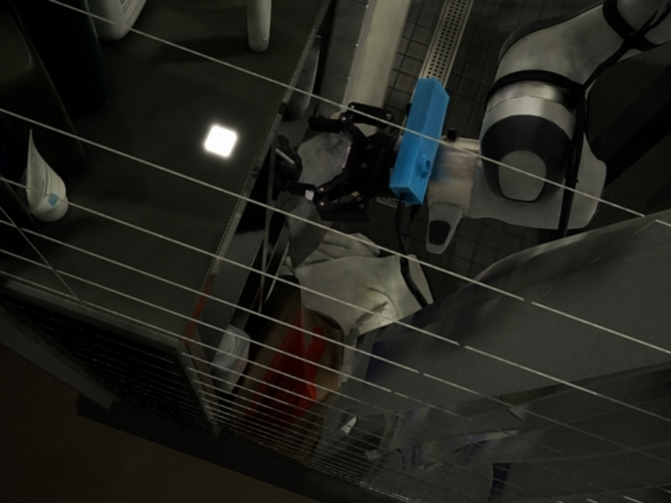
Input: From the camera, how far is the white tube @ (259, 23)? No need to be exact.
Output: 58 cm.
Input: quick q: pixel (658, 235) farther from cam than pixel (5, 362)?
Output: No.
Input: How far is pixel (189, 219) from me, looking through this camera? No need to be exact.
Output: 57 cm.
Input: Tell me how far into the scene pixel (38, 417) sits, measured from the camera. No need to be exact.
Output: 142 cm.
